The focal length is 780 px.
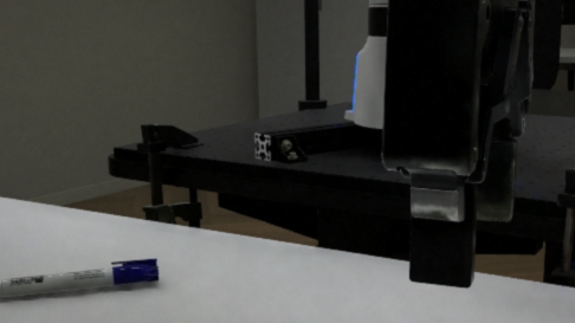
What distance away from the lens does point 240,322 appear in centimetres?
57.8

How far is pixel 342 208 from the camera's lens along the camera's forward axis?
82.7cm

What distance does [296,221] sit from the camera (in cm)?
95.5

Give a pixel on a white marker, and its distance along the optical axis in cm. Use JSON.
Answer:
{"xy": [23, 284], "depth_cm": 63.7}

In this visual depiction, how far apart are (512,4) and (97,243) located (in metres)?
0.584

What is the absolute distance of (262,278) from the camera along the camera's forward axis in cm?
67.4

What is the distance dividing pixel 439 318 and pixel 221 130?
24.58 inches

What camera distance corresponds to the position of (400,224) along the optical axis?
2.875 ft

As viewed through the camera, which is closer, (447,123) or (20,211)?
(447,123)

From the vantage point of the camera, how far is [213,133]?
1.119 m

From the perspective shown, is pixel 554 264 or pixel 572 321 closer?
pixel 572 321

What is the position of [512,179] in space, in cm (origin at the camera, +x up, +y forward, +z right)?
(-0.8, 33.7, 9.8)

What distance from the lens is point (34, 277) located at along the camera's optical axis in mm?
643

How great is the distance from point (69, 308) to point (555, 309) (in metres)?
0.377

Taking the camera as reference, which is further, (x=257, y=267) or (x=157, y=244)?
(x=157, y=244)

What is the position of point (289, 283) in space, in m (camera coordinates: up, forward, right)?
(-0.103, 0.661, 0.002)

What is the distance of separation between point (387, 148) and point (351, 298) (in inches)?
15.92

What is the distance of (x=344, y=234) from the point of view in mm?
907
